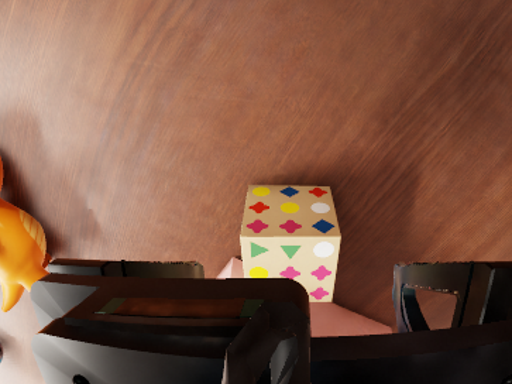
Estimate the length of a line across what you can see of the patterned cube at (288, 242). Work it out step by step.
Physical size ~ 5.4 cm
Edges: (241, 241), (339, 244)
Apparent size = sqrt((339 - 241)**2 + (244 - 241)**2) = 98 px
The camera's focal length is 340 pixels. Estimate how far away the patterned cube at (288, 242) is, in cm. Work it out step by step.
Depth = focal length * physical size / apparent size = 340 * 5.4 / 98 = 18.7 cm
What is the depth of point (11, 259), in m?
0.185
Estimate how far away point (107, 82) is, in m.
0.174
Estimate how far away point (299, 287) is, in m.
0.069
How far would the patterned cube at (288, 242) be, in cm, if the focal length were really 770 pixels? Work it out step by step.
Depth = focal length * physical size / apparent size = 770 * 5.4 / 98 = 42.4 cm
